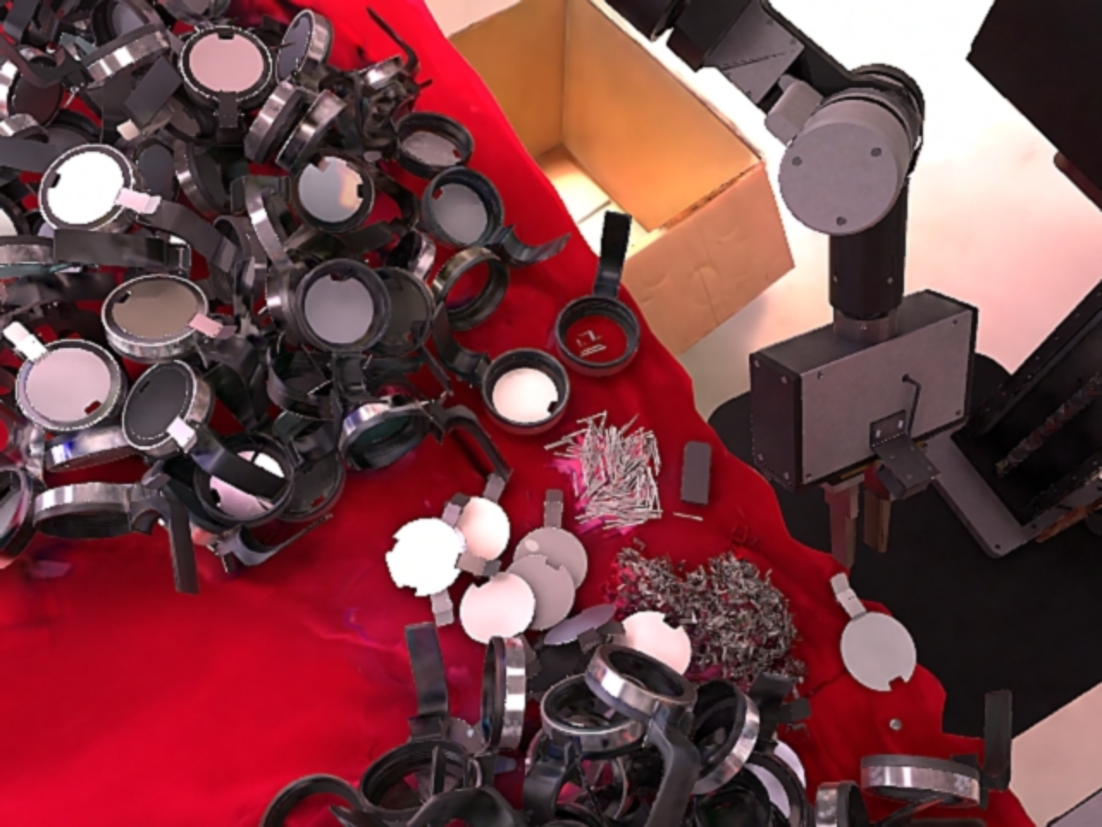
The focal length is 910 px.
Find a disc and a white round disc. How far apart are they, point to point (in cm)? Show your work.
Disc: at (551, 540), depth ~ 70.5 cm
White round disc: at (512, 405), depth ~ 76.0 cm
Offset in the image plane ~ 11.0 cm
Depth offset = 76.0 - 70.5 = 5.5 cm
Distance = sqrt(offset in the image plane**2 + depth offset**2) = sqrt(11.0**2 + 5.5**2) = 12.3 cm
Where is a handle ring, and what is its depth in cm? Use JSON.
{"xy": [887, 779], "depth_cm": 57.9}
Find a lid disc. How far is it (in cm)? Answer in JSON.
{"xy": [866, 659], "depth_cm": 66.9}
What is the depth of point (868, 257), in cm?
51.7
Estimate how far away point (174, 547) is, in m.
0.606
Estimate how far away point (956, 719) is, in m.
1.051
